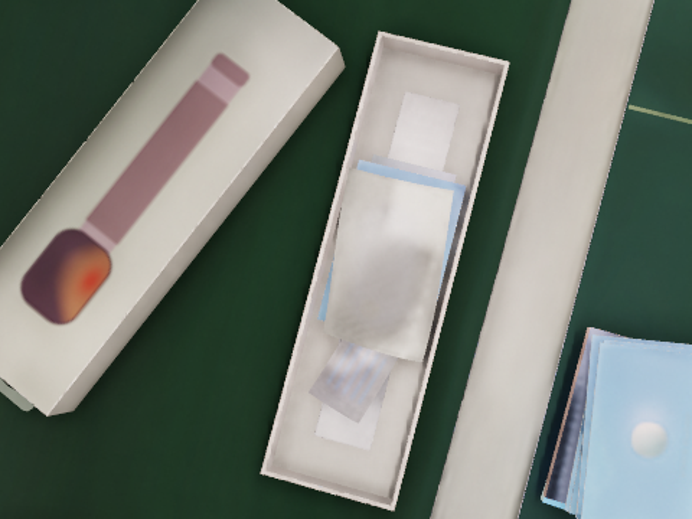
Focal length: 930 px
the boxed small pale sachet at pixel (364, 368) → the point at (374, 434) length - 3 centimetres
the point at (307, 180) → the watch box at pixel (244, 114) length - 5 centimetres
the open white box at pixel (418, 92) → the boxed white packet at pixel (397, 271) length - 10 centimetres
